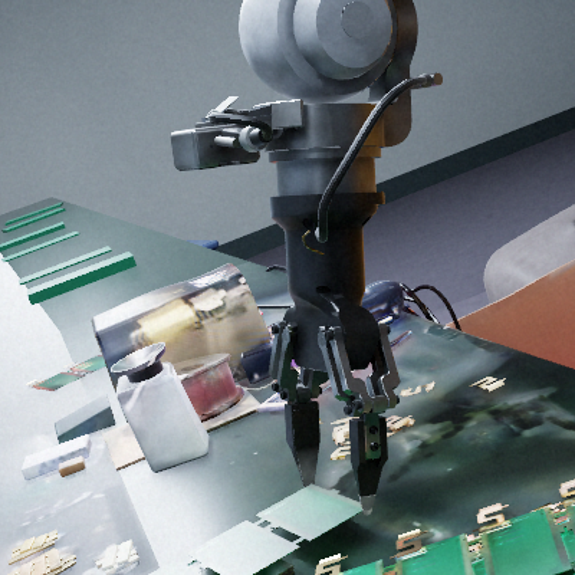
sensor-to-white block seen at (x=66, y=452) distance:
1117 millimeters
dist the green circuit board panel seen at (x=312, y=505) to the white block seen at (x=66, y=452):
427 millimeters
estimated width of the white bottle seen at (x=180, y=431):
56 millimeters
